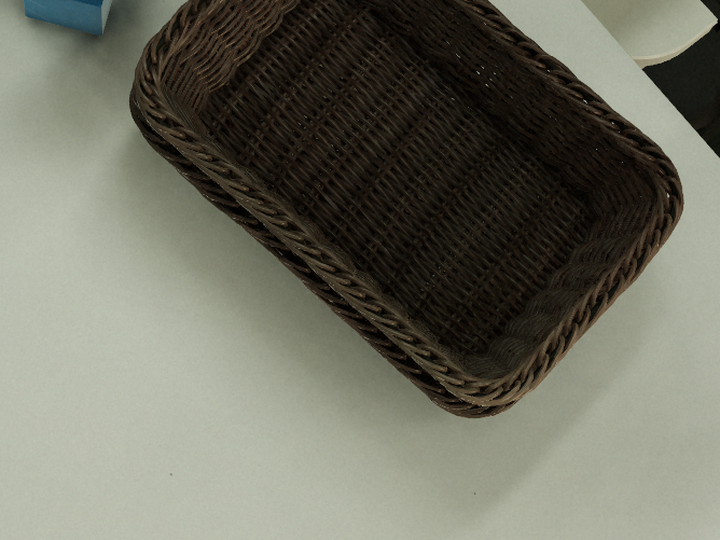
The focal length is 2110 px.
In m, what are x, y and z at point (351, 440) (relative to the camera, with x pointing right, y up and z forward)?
(-0.005, -0.102, 1.271)

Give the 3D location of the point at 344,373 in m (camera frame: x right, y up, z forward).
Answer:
(-0.009, -0.063, 1.281)

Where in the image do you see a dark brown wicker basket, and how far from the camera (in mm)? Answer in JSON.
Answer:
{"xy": [177, 119], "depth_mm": 1204}

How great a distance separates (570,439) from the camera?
1.286 meters

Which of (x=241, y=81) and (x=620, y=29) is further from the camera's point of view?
(x=620, y=29)

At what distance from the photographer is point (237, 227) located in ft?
4.257

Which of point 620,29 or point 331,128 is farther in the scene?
point 620,29

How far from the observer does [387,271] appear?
1255 millimetres

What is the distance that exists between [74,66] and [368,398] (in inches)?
10.88

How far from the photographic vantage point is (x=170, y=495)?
1251 millimetres

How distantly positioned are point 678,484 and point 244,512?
0.264 meters

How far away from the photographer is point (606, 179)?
126.8 cm

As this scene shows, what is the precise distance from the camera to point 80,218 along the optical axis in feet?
4.227

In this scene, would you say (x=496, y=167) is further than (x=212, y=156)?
Yes

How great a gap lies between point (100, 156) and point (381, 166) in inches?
6.93

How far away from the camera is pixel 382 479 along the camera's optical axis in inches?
49.89

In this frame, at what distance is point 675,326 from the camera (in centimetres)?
131.1

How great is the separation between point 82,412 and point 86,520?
0.064 metres
